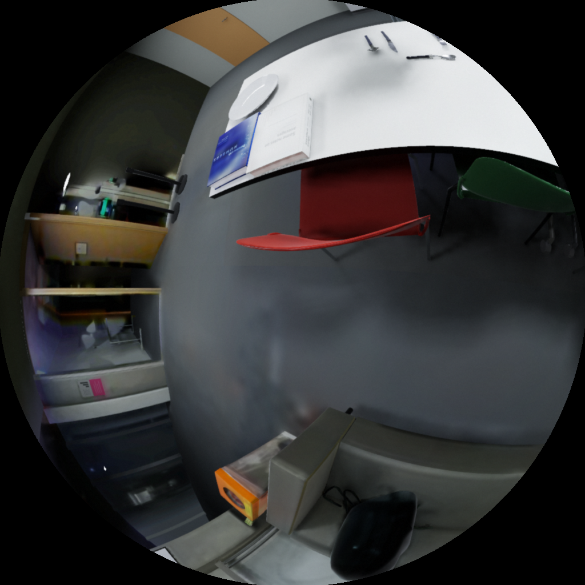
closer to camera: the white book @ (291,131) or the blue book @ (240,138)?
A) the white book
B) the blue book
A)
What's the depth to the red chair @ (339,186)?
A) 67.1 cm
B) 119.2 cm
A)
Camera-to-white plate @ (256,91) range?
A) 53.0 cm
B) 26.7 cm
A)
Distance of the green chair @ (493,183) relative to the white book @ (291,131)?
A) 15.0 cm
B) 48.9 cm
C) 8.3 cm
D) 27.1 cm
B)
Estimate the camera's range to the green chair @ (493,183).
A) 23.1 cm
B) 47.7 cm
C) 98.5 cm
D) 11.2 cm
A)
Tell me if pixel (308,279) is nearer to the camera than 290 cm.
A) Yes
B) No
A)
For this image, is pixel (344,221) less than 30 cm away from the camera?
A) No
B) Yes
A)
